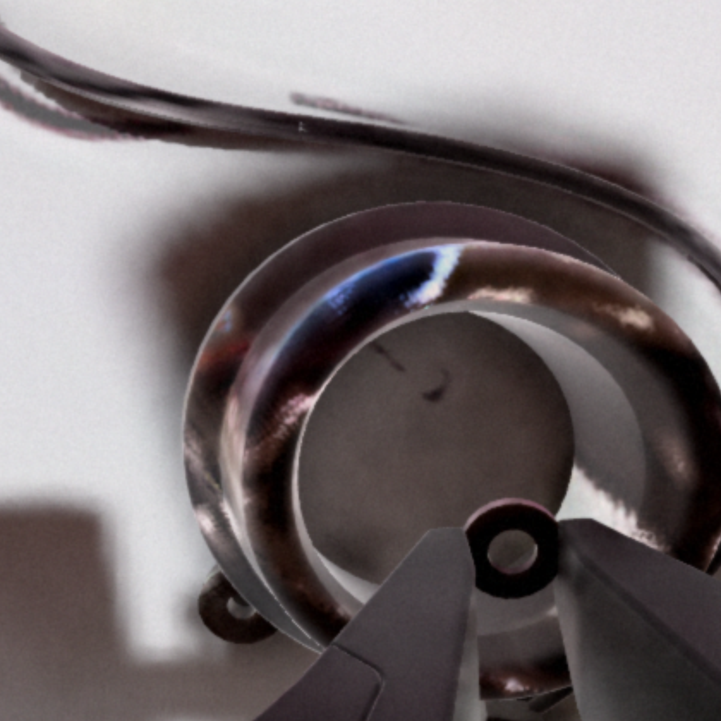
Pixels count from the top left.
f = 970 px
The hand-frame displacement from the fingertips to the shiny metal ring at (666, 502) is 24mm right, 1mm up and 15mm forward.
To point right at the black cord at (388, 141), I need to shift 12mm left and 44mm up.
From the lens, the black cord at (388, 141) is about 126mm away.
